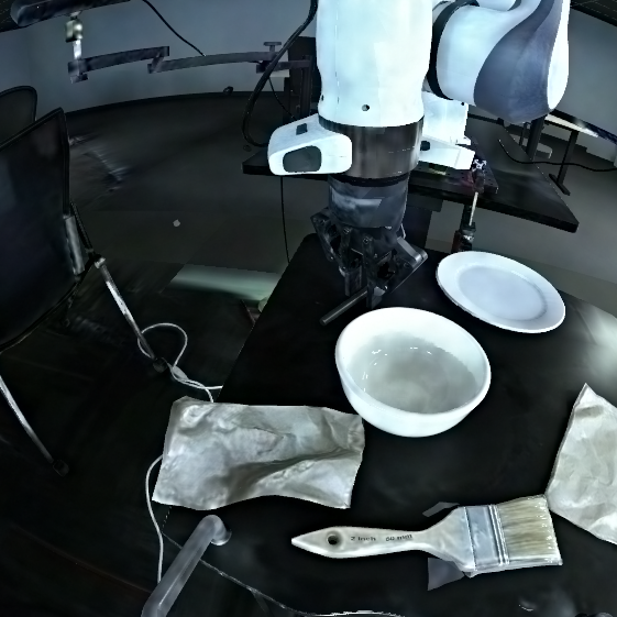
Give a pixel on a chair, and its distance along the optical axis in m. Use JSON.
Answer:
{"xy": [17, 282], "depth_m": 0.901}

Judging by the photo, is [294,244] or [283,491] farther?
[294,244]

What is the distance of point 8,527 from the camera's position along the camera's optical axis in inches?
33.30

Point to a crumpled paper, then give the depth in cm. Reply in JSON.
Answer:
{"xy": [235, 440], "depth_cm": 31.4}

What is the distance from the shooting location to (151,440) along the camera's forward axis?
3.705 ft

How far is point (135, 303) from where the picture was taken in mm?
1697

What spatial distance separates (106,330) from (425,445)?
1.566m

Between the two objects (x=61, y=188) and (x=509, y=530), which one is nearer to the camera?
(x=509, y=530)

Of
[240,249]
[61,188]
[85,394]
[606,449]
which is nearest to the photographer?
[606,449]

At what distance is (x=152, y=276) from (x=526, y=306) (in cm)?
175.2

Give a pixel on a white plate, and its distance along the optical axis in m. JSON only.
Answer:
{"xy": [487, 286], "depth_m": 0.512}

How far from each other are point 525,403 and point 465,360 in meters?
0.090

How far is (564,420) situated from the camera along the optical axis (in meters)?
0.330

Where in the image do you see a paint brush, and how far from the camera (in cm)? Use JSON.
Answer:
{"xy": [480, 530], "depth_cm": 23.6}

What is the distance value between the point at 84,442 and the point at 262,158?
1.029 metres

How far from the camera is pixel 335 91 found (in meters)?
0.273

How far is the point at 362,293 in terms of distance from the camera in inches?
18.60

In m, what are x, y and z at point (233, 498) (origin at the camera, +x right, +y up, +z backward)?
(-0.058, -0.136, -0.264)

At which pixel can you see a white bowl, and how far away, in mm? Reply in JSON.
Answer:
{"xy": [392, 393], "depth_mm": 355}

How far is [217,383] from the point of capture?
51.99 inches

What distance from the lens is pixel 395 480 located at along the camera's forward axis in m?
0.290

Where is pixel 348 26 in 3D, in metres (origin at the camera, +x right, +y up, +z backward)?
(0.019, 0.195, -0.228)
